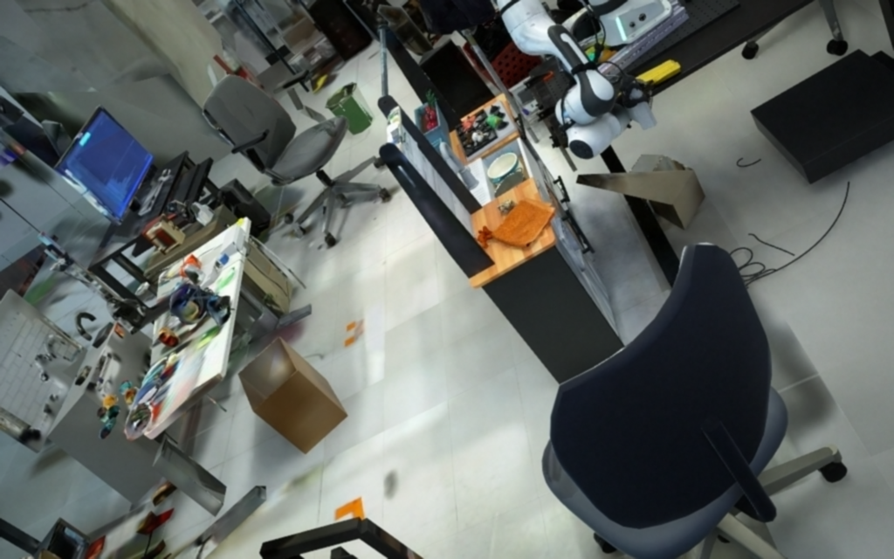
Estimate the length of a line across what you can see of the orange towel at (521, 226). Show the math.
Actual size ≈ 17.6 cm
Opposite edges: (506, 244), (542, 202)
Size in pixels = √((542 - 506)² + (244 - 202)²) = 55 px
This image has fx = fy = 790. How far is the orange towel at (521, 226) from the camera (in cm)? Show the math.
Depth = focal length · actual size / size in pixels = 790 · 17.6 / 55 = 252.8 cm
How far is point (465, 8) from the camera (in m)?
3.508
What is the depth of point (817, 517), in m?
1.957
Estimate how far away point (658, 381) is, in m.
1.276
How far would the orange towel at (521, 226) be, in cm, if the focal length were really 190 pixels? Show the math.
Depth = focal length · actual size / size in pixels = 190 · 17.6 / 55 = 60.8 cm
